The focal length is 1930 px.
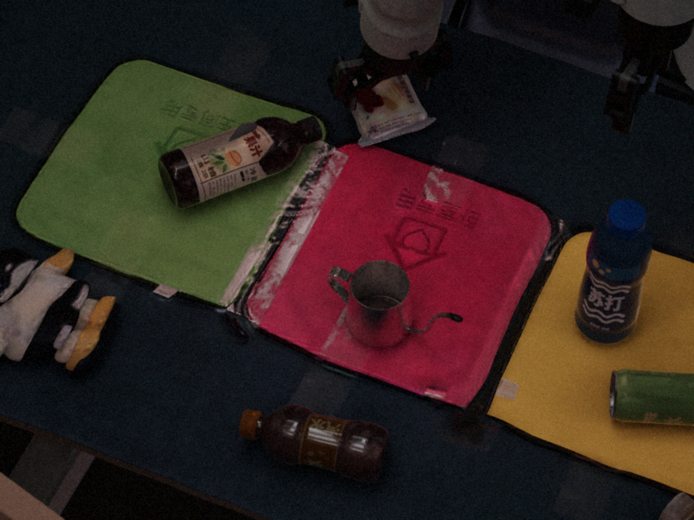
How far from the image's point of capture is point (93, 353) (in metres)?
2.103

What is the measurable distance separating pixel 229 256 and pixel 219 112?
0.691 feet

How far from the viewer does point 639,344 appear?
214.3cm

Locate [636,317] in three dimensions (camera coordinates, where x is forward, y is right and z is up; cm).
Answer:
(211.6, 31.7, -6.3)

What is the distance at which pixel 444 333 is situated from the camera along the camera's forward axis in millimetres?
2150

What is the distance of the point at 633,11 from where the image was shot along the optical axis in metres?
1.810

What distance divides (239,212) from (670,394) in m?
0.545

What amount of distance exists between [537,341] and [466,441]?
5.87 inches

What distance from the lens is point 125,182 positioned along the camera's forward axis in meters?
2.266

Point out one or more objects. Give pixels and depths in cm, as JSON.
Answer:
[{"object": "dark juice bottle", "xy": [280, 147], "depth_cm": 222.5}, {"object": "steel pitcher", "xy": [383, 282], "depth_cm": 215.2}, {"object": "green drink can", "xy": [648, 390], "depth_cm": 204.6}, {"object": "blue drink bottle", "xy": [610, 264], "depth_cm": 201.2}, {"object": "soda bottle", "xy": [350, 443], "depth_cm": 200.7}]

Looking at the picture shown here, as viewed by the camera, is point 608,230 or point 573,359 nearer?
point 608,230

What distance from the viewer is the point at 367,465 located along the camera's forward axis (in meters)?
2.004

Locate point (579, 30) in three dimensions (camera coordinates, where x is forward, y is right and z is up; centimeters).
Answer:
(256.5, 31.0, 30.5)

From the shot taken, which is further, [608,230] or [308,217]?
[308,217]

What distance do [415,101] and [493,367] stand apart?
14.50 inches

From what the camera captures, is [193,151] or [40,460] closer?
[193,151]

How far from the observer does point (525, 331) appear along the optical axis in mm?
2152

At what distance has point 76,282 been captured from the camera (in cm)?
213.3
